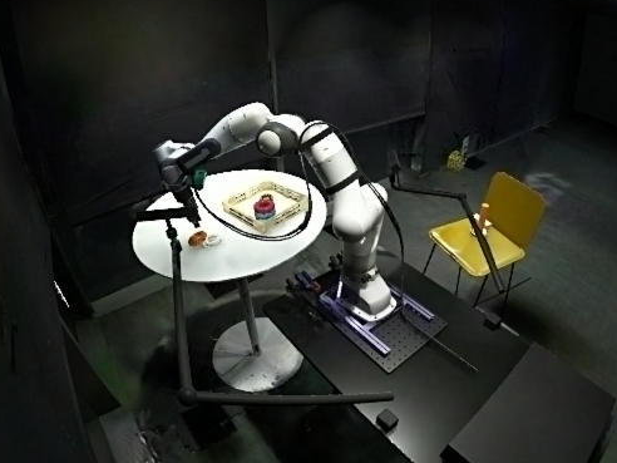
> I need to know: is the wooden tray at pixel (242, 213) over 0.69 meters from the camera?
yes
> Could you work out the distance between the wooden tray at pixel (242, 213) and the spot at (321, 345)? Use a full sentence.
distance from the wooden tray at pixel (242, 213) to the spot at (321, 345) is roughly 0.69 meters
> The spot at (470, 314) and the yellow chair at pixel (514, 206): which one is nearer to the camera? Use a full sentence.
Between the yellow chair at pixel (514, 206) and the spot at (470, 314), the nearer to the camera turns out to be the spot at (470, 314).
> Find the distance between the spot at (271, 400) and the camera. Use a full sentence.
The distance between the lens and the spot at (271, 400) is 0.66 meters.
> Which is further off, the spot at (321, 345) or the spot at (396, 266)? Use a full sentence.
Of the spot at (321, 345) and the spot at (396, 266), the more remote from the camera is the spot at (396, 266).
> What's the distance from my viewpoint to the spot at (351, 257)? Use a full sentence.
Seen from the camera, the spot at (351, 257) lies at a depth of 1.13 meters.
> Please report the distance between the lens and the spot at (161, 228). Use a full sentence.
From the viewpoint of this photo, the spot at (161, 228) is 1.58 meters away.
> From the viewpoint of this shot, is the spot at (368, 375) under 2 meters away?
yes
